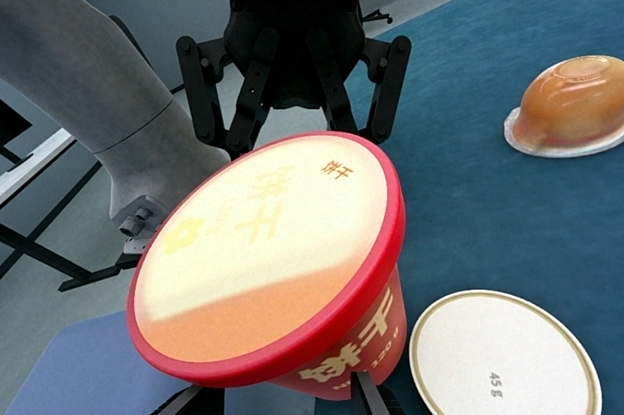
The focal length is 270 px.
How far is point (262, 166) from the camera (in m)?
0.138
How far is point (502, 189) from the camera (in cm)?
23.5
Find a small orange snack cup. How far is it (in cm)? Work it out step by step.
Pixel: (553, 117)
Edge pixels: (568, 60), (572, 157)
Size in the image = √((572 - 568)² + (157 - 60)²) = 97 px
True size ≈ 7.9 cm
Depth = focal length · true size / size in the image = 270 · 7.9 / 97 = 22.0 cm
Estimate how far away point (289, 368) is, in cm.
7.4
